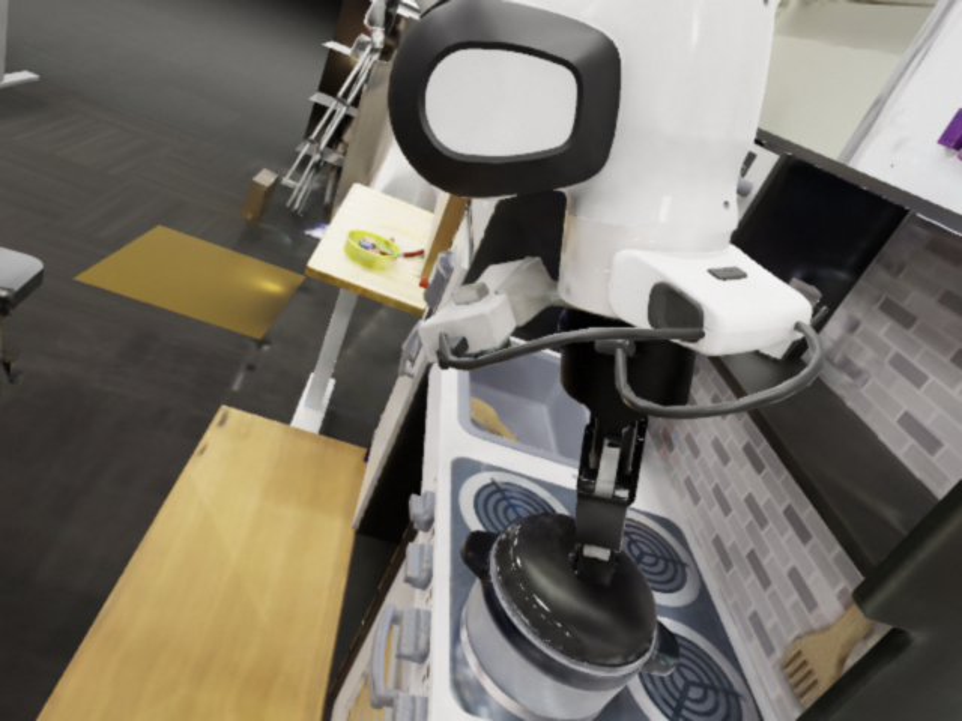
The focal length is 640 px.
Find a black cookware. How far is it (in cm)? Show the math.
Position in the image: (537, 556)
Edges: (498, 540), (652, 639)
Size in pixels = √((652 - 498)² + (639 - 540)²) = 183 px
True size ≈ 11.4 cm
Distance = focal length · true size / size in pixels = 640 · 11.4 / 183 = 39.9 cm
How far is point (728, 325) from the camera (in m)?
0.27
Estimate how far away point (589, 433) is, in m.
0.37
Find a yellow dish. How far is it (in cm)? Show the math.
Position in the image: (366, 257)
Edges: (345, 242), (396, 259)
Size in pixels = √((396 - 345)² + (259 - 242)²) = 54 px
True size ≈ 10.9 cm
Distance = focal length · true size / size in pixels = 640 · 10.9 / 54 = 129.2 cm
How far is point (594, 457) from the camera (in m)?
0.36
